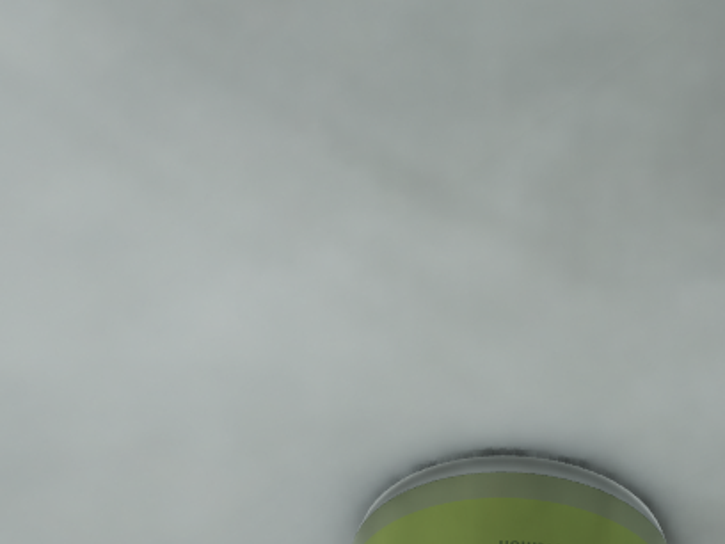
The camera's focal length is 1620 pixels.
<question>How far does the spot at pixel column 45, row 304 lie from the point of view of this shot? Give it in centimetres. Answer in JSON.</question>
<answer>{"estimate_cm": 30.5}</answer>
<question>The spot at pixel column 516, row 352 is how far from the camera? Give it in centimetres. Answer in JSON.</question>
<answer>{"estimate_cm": 30.4}</answer>
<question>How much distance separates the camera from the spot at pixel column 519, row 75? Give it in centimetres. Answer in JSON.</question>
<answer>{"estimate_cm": 25.7}</answer>
